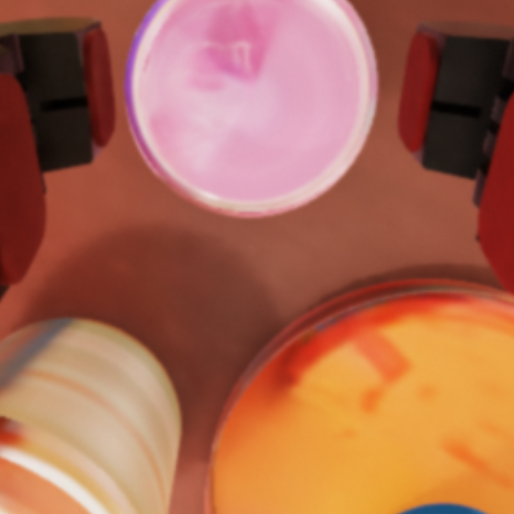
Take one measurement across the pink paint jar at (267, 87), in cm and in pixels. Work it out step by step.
True size ≈ 7.8 cm
Edge pixels: (124, 87), (378, 87)
Size in pixels = 378 - 124 = 254 px
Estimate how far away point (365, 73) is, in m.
0.147
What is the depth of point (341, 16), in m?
0.147
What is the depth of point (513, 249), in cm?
7.9
